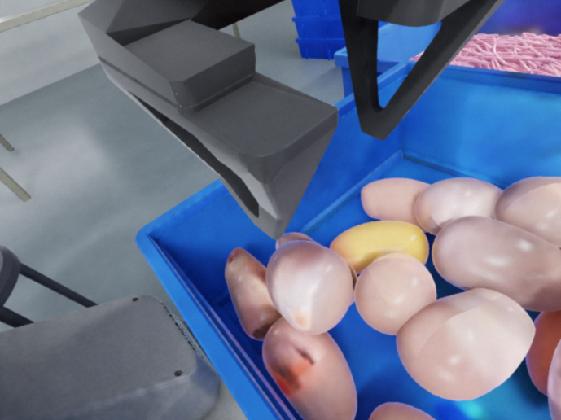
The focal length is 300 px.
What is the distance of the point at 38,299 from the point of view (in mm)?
1087

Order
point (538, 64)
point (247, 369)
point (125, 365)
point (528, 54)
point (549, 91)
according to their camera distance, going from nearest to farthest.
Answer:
point (247, 369)
point (549, 91)
point (125, 365)
point (538, 64)
point (528, 54)

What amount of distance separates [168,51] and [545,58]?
2.433 feet

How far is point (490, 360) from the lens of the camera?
0.666 ft

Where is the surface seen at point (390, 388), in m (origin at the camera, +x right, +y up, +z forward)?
(0.107, -0.174, 0.288)

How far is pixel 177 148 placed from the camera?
172.3 cm

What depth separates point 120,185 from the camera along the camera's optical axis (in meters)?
1.556

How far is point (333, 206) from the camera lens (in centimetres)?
47.0

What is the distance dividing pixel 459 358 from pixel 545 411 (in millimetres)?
136

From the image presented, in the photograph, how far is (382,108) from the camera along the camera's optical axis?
0.506 ft

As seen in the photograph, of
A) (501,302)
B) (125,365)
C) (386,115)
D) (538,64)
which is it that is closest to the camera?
(386,115)

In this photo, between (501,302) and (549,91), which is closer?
(501,302)

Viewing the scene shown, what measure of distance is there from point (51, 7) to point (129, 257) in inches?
49.04

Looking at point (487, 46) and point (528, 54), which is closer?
point (528, 54)

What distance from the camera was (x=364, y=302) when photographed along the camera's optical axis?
0.841ft

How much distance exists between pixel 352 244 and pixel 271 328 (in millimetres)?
141

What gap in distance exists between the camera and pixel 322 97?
5.896 ft

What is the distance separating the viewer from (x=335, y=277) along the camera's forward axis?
239mm

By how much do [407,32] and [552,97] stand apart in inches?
21.77

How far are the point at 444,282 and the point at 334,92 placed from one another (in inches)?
65.59

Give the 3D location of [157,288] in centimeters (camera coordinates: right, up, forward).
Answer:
(-42.4, -27.1, 101.1)

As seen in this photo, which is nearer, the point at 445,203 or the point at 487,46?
the point at 445,203

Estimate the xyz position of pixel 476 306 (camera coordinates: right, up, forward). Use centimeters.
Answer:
(15.2, -7.5, 23.3)
